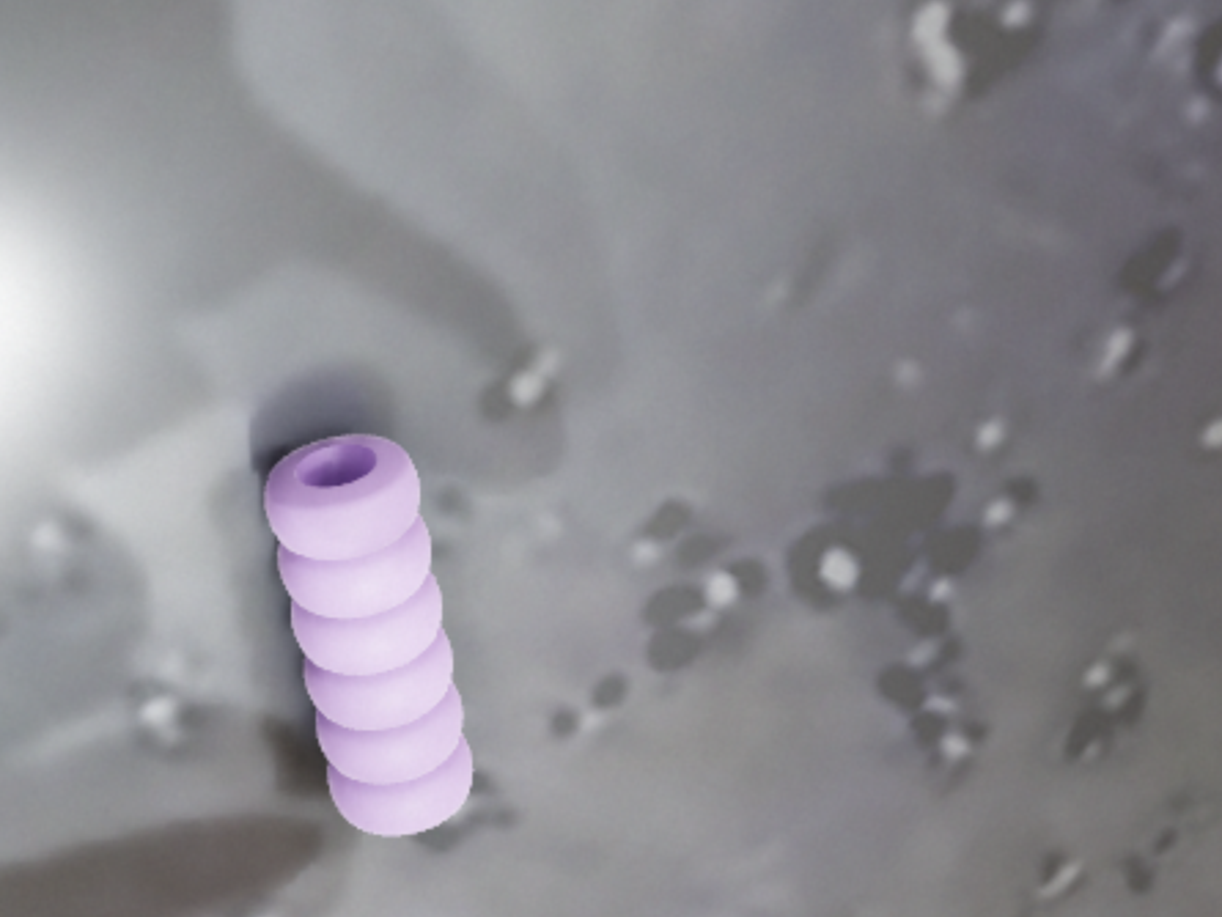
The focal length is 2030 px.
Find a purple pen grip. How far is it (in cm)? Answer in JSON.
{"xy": [372, 687], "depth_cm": 18.6}
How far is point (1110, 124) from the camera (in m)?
0.205
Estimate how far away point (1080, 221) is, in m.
0.208
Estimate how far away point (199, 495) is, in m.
0.190
